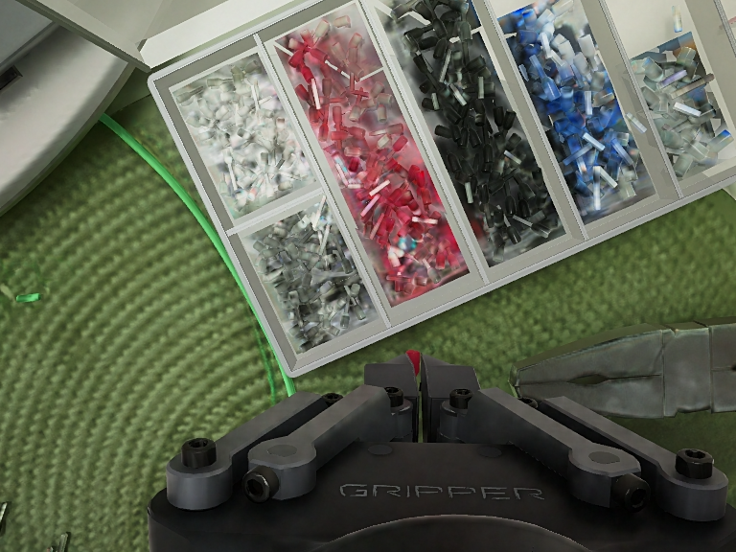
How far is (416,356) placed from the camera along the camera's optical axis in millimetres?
231

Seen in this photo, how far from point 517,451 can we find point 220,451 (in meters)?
0.054

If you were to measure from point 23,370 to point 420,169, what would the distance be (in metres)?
0.164

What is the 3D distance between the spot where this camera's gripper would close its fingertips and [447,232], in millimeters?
51

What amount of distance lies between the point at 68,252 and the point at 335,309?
101 millimetres

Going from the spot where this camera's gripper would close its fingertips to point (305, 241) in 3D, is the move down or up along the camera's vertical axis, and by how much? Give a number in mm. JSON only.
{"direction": "up", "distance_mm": 37}

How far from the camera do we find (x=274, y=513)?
118 mm

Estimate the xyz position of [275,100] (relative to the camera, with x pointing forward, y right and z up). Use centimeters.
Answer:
(26.4, -3.2, 6.0)

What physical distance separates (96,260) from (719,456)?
240 mm

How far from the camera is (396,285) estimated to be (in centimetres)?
26.6

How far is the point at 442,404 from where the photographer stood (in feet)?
0.545

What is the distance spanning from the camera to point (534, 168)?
260mm

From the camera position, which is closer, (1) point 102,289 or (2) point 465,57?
(2) point 465,57

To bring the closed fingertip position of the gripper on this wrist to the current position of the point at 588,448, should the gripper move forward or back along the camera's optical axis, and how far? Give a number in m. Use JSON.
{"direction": "back", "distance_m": 0.109}

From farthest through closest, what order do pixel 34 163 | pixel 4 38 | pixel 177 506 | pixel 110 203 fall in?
pixel 110 203 → pixel 34 163 → pixel 4 38 → pixel 177 506

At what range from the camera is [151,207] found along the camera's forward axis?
0.911 ft

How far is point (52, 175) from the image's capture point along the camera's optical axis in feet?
0.908

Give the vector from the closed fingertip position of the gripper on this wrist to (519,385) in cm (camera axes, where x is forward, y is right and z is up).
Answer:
(2.0, 3.7, -1.1)

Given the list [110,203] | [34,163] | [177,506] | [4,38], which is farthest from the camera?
[110,203]

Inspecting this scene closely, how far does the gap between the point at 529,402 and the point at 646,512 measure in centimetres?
4.4

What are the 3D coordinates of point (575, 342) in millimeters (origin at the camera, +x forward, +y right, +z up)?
(264, 71, -23)

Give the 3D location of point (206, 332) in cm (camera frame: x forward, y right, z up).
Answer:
(28.3, -5.9, -2.1)

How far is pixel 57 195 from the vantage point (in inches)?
10.93

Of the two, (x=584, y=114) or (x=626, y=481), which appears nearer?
(x=626, y=481)

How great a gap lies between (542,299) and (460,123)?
0.232 ft

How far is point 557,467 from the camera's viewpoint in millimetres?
131
